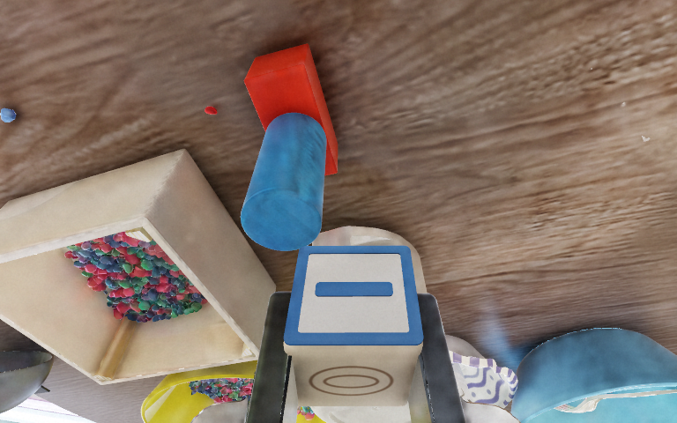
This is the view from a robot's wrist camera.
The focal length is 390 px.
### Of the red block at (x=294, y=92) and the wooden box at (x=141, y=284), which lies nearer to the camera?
That would be the red block.

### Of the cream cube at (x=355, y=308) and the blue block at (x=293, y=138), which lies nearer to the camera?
That would be the cream cube.

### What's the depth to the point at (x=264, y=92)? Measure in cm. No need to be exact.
17 cm.

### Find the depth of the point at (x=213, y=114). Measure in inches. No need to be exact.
Estimated at 8 in.

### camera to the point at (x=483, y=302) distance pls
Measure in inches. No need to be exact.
Looks like 12 in.

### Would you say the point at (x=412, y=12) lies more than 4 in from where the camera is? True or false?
true

